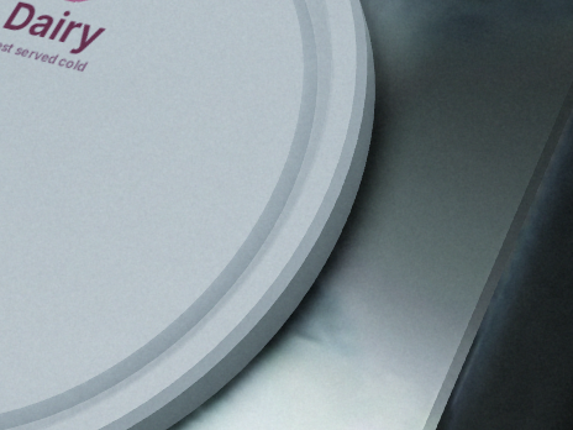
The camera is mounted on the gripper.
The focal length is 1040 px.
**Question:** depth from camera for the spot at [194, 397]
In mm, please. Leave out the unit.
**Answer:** 316

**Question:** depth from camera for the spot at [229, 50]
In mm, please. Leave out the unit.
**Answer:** 370

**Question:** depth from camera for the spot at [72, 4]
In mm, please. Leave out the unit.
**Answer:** 402

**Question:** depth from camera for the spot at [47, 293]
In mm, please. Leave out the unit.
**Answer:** 341

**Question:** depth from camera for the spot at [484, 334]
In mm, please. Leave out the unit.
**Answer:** 316

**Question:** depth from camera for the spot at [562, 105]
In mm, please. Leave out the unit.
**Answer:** 342

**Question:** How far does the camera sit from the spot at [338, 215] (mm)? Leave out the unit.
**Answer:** 333

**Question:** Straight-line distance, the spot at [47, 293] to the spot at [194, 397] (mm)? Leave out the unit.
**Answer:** 64

